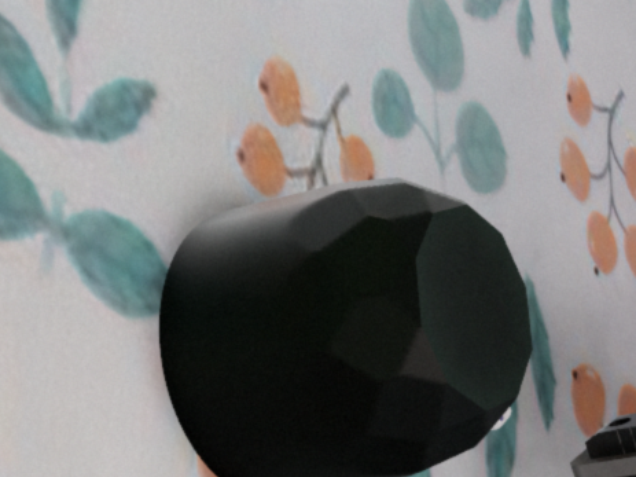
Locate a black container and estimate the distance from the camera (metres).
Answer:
(337, 397), 0.367 metres

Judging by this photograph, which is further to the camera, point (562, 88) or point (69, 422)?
point (562, 88)

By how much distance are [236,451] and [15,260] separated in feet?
0.236

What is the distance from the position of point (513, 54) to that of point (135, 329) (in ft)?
0.735

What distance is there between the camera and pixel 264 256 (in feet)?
1.244

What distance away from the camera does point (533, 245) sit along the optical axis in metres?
0.542

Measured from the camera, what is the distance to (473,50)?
1.769 ft

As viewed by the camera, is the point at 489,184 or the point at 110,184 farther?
the point at 489,184

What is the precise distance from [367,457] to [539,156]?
0.209 metres

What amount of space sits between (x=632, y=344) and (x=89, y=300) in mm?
265

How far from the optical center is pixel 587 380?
55.0 centimetres

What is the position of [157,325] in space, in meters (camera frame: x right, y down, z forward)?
(-0.039, 0.021, 0.391)

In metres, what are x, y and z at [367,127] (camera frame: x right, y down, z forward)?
(0.015, -0.033, 0.481)

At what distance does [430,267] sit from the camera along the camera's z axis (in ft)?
1.212

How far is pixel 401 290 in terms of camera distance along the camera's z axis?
362 millimetres

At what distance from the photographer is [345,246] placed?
1.209 ft

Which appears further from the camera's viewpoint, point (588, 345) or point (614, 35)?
point (614, 35)

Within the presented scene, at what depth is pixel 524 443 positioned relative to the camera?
51.1cm
